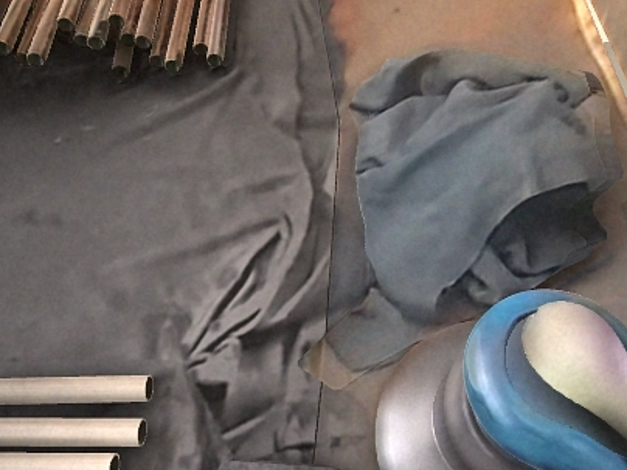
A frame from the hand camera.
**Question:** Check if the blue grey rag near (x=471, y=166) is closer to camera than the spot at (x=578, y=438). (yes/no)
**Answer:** no

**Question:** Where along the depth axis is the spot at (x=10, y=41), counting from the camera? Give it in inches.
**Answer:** 17.6 in

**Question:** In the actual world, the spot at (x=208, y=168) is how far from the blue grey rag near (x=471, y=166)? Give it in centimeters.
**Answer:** 17.6 cm

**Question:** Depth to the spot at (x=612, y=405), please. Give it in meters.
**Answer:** 0.213 m

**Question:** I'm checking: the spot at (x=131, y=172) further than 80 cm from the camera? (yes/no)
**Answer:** no

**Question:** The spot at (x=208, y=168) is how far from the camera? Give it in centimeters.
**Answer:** 42.3 cm

